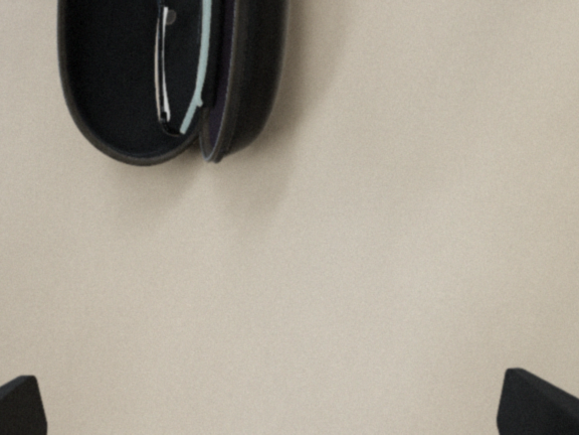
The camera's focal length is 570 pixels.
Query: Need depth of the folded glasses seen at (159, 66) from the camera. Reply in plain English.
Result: Relative to the camera, the folded glasses seen at (159, 66) sits at a depth of 26.8 centimetres.
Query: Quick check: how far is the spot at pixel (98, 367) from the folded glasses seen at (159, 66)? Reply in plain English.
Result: The real-world distance between the spot at pixel (98, 367) and the folded glasses seen at (159, 66) is approximately 16.4 centimetres.
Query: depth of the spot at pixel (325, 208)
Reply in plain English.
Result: Measured from the camera, the spot at pixel (325, 208) is 26.9 centimetres away.
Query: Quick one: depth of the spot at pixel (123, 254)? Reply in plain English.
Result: From where the picture was taken, the spot at pixel (123, 254) is about 31.1 centimetres away.
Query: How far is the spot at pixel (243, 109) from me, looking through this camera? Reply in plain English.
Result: The range from the camera to the spot at pixel (243, 109) is 23.4 centimetres.
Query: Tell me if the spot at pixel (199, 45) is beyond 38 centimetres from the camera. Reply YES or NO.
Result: NO
